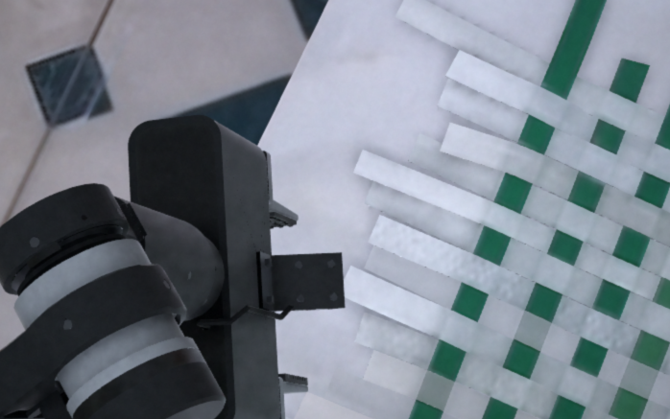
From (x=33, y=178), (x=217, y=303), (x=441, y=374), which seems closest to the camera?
(x=217, y=303)

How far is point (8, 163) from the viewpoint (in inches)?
70.44

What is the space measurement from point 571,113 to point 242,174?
0.300 meters

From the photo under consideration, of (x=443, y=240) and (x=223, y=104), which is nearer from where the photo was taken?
(x=443, y=240)

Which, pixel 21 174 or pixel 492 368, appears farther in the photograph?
pixel 21 174

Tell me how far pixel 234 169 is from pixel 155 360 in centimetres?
21.2

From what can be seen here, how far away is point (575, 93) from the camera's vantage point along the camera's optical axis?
1324mm

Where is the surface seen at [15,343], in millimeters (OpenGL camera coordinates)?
(-124, -52, -895)

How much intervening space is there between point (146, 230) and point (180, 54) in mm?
873

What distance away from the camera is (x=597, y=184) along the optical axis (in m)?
1.315

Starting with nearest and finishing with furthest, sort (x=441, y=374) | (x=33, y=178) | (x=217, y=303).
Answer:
1. (x=217, y=303)
2. (x=441, y=374)
3. (x=33, y=178)

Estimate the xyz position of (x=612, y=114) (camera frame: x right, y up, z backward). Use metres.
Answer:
(0.160, 0.055, -1.322)

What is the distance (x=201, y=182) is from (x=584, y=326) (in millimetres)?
326

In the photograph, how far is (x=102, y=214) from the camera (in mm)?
899

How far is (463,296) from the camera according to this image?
1.300m

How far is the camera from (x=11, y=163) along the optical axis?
1789mm

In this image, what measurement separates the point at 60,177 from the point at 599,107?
59.3cm

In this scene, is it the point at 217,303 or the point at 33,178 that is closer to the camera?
the point at 217,303

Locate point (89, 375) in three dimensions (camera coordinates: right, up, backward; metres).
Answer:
(-0.094, -0.063, -0.880)

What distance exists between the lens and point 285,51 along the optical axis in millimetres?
1815

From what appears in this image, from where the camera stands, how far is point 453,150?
1.309m

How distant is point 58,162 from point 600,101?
23.46 inches

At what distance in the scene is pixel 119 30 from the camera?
71.36 inches
